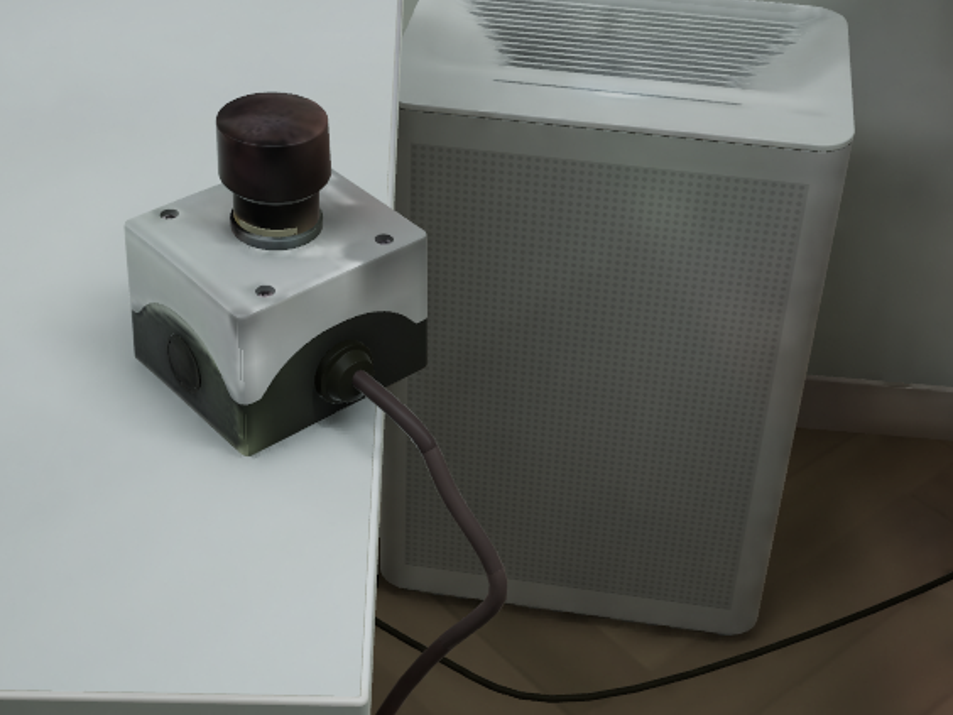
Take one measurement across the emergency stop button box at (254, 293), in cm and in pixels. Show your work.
Real span ~ 9.9 cm
Edges: (155, 375), (373, 196)
Span in pixels = sqrt((373 - 155)**2 + (375 - 196)**2) = 282 px
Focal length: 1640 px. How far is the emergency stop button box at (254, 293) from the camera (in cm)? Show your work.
Depth = focal length * real span / span in pixels = 1640 * 9.9 / 282 = 57.6 cm
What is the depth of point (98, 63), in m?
0.770
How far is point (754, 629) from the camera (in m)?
1.476
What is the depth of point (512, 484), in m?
1.392
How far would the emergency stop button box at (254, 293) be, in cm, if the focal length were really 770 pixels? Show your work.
Depth = focal length * real span / span in pixels = 770 * 9.9 / 282 = 27.0 cm
